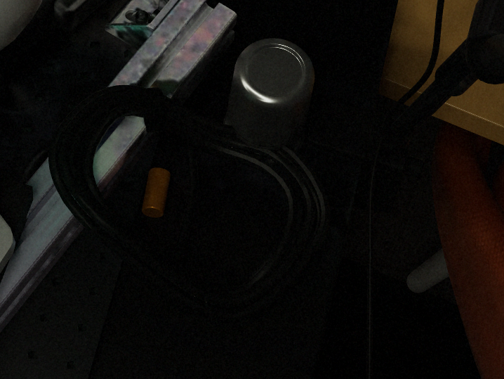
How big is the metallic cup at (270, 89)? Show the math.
Physical span ≈ 7.9 cm
Edge pixels: (260, 149), (279, 38)
Apparent span = √((279 - 260)² + (149 - 38)²) = 113 px
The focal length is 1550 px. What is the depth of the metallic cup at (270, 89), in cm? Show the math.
Depth = focal length · physical span / apparent span = 1550 · 7.9 / 113 = 108.4 cm
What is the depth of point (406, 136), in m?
1.061
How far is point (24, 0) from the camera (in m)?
0.647
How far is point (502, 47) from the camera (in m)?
0.875
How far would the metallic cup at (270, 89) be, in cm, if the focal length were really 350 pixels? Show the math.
Depth = focal length · physical span / apparent span = 350 · 7.9 / 113 = 24.5 cm
